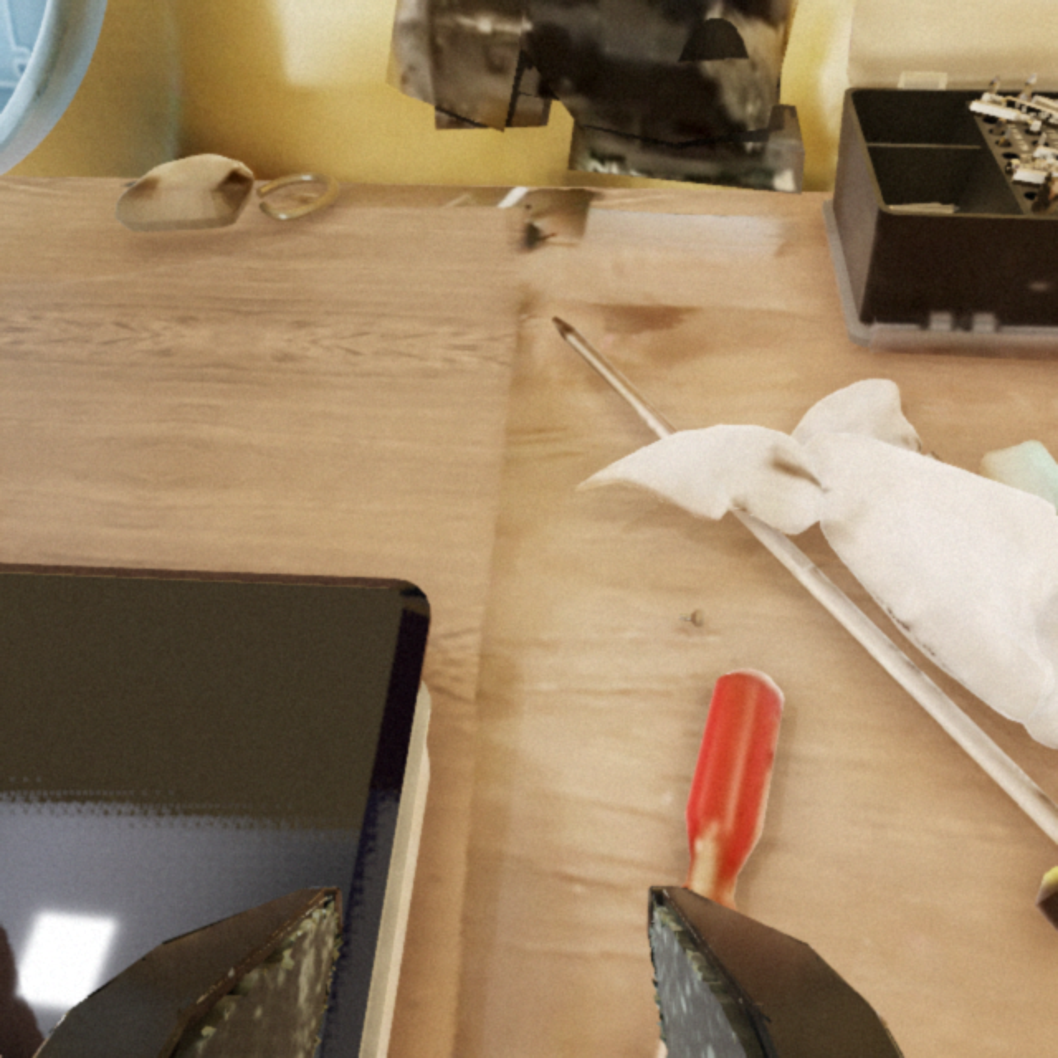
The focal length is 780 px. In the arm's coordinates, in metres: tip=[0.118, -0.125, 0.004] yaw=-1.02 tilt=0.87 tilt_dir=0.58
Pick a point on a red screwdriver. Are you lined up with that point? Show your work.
Red screwdriver: pixel (718, 804)
Where the gripper would land, going straight down: (526, 1028)
Offset right in the picture ≈ 0.038 m
Offset up in the picture ≈ 0.037 m
Picture right, in the arm's axes = (cos(yaw), sin(yaw)) = (cos(-1.02), sin(-1.02)) = (0.523, -0.852)
Picture up, in the arm's axes = (-sin(yaw), cos(yaw)) = (0.852, 0.523)
Move = offset right × picture right + offset up × picture up = 0.038 × (0.523, -0.852) + 0.037 × (0.852, 0.523) = (0.051, -0.013) m
Target = tip + move = (0.118, -0.125) + (0.051, -0.013) = (0.169, -0.138) m
Distance to move = √(0.051² + (-0.013)²) = 0.053 m
Lined up (within 0.02 m)? 0.053 ≥ 0.02, so no
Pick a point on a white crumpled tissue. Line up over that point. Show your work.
White crumpled tissue: pixel (913, 559)
Where the gripper would land, going straight down: (526, 1028)
Offset right in the picture ≈ 0.086 m
Offset up in the picture ≈ 0.086 m
Picture right, in the arm's axes = (cos(yaw), sin(yaw)) = (cos(-1.02), sin(-1.02)) = (0.523, -0.852)
Picture up, in the arm's axes = (-sin(yaw), cos(yaw)) = (0.852, 0.523)
Move = offset right × picture right + offset up × picture up = 0.086 × (0.523, -0.852) + 0.086 × (0.852, 0.523) = (0.118, -0.028) m
Target = tip + move = (0.118, -0.125) + (0.118, -0.028) = (0.236, -0.153) m
Distance to move = √(0.118² + (-0.028)²) = 0.121 m
Lined up to begin with (within 0.02 m)? 0.121 ≥ 0.02, so no
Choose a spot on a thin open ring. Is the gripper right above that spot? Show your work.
Thin open ring: pixel (313, 205)
Where the gripper would land, going straight down: (526, 1028)
Offset right in the picture ≈ -0.089 m
Offset up in the picture ≈ 0.285 m
Picture right, in the arm's axes = (cos(yaw), sin(yaw)) = (cos(-1.02), sin(-1.02)) = (0.523, -0.852)
Picture up, in the arm's axes = (-sin(yaw), cos(yaw)) = (0.852, 0.523)
Move = offset right × picture right + offset up × picture up = -0.089 × (0.523, -0.852) + 0.285 × (0.852, 0.523) = (0.196, 0.225) m
Target = tip + move = (0.118, -0.125) + (0.196, 0.225) = (0.314, 0.100) m
Distance to move = √(0.196² + 0.225²) = 0.298 m
Lined up (within 0.02 m)? 0.298 ≥ 0.02, so no
